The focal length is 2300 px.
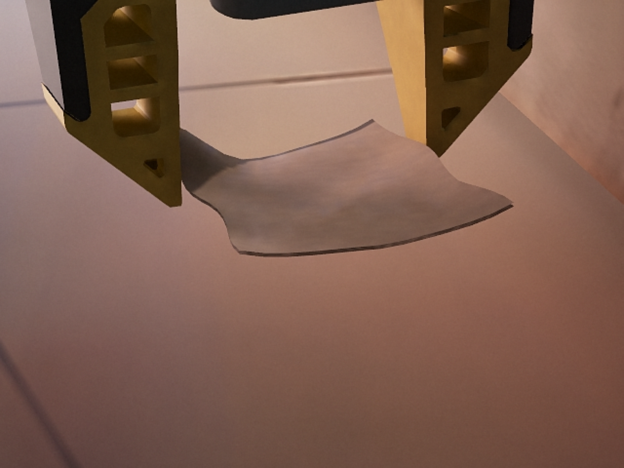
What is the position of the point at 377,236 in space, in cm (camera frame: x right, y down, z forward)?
(1.3, 0.0, 46.4)

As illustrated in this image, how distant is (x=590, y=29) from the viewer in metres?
0.829

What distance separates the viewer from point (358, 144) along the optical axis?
546 mm

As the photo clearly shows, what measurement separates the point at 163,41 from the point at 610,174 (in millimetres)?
362

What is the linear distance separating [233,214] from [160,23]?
44 mm

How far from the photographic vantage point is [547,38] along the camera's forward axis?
0.857m

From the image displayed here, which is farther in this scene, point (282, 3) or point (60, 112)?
point (60, 112)

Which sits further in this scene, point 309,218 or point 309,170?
point 309,170

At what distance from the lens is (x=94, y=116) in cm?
49.8

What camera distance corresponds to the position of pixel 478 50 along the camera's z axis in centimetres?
52.4

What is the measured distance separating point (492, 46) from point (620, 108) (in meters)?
0.308

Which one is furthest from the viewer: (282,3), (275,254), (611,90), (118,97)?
(611,90)

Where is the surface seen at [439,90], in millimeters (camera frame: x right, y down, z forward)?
(29, -32, 518)

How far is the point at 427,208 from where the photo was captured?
481mm

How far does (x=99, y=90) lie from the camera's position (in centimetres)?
49.5

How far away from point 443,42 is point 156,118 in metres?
0.066

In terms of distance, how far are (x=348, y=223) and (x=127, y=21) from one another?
7.9cm

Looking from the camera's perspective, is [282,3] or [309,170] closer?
[282,3]

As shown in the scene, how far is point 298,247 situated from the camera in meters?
0.459

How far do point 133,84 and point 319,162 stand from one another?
56 millimetres

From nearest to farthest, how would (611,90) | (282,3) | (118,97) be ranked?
1. (282,3)
2. (118,97)
3. (611,90)

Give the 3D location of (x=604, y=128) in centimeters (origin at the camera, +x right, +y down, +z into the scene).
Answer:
(10.5, -3.8, 82.6)

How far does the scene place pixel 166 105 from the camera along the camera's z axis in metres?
0.502
